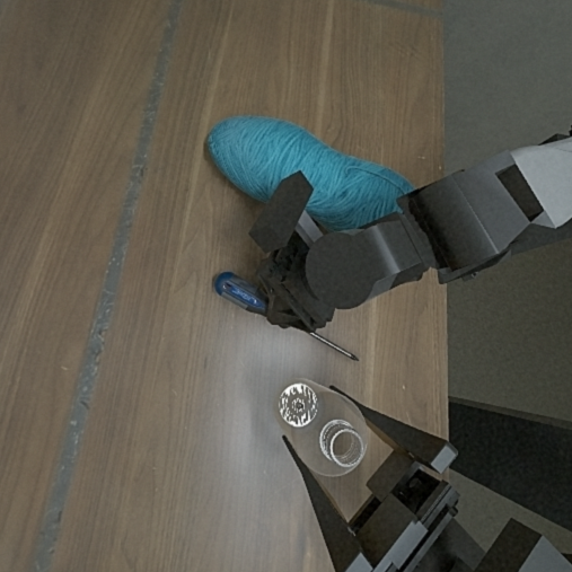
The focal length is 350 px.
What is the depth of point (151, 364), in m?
0.429
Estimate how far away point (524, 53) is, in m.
0.950
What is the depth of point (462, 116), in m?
1.205
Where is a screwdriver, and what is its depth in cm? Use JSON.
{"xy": [252, 293], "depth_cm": 43.6}
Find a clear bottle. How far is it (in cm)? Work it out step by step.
Position in the image: (313, 408)
Edge pixels: (290, 443), (355, 403)
Apparent size = √((355 - 290)² + (443 - 403)²) = 76 px
Actual size ≈ 6.2 cm
Distance from the camera = focal length × actual size / apparent size = 350 × 6.2 / 76 = 28.6 cm
